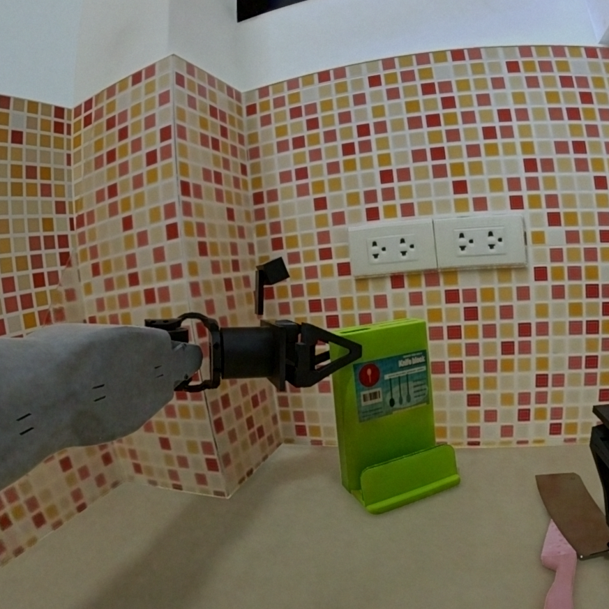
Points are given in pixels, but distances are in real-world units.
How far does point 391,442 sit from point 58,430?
37.9 centimetres

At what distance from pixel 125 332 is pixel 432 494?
0.38 metres

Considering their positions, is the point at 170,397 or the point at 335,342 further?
the point at 335,342

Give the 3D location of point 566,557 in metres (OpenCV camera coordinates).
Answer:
(0.232, 0.222, 0.268)

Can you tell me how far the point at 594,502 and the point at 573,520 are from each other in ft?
0.15

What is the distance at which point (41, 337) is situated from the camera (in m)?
0.27

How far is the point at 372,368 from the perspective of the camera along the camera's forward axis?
1.548ft

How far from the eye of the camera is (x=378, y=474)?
0.45 meters

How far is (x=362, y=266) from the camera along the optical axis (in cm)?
57.7

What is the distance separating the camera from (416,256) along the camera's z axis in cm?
54.7

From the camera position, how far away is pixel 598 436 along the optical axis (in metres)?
0.25

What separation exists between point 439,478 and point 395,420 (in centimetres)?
9.5

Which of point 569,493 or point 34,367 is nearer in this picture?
point 34,367

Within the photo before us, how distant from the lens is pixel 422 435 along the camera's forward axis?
498 mm

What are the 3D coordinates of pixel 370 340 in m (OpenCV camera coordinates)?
(0.075, 0.040, 0.470)

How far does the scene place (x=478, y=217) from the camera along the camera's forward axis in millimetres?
508

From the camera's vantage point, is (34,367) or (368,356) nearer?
(34,367)
